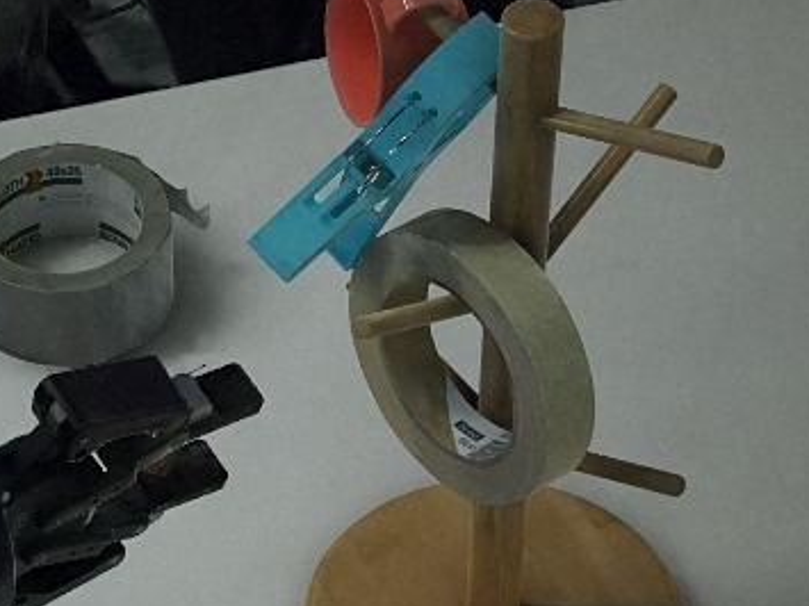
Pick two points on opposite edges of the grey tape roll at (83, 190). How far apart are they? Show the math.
Real size ≈ 11.2 cm
Edges: (17, 357), (112, 150)
Apparent size = √((112 - 17)² + (357 - 150)²) = 228 px
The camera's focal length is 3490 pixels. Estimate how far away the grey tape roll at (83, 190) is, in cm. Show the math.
Depth = focal length · real size / apparent size = 3490 · 11.2 / 228 = 171.4 cm
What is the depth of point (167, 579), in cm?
153.9
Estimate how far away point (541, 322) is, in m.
1.299
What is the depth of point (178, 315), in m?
1.651
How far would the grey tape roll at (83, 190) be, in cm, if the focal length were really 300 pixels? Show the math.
Depth = focal length · real size / apparent size = 300 · 11.2 / 228 = 14.7 cm
